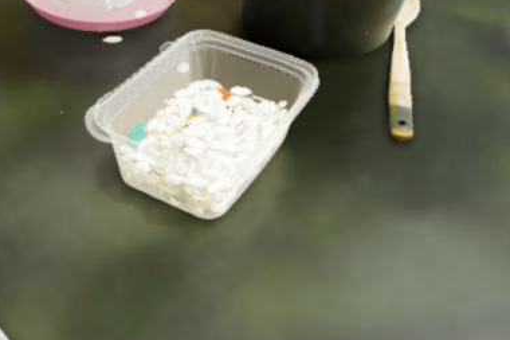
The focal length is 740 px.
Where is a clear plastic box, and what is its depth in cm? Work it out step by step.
Location: (112, 108)
Endpoints: (147, 64), (266, 163)
Size in pixels = √((266 - 147)² + (163 - 64)²) = 155 px
Real size ≈ 13.4 cm
Distance = focal length · real size / size in pixels = 740 · 13.4 / 155 = 64.0 cm
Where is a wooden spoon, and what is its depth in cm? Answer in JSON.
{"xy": [396, 104], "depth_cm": 72.1}
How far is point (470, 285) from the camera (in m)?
0.551
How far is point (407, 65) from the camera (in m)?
0.776
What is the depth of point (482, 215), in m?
0.612
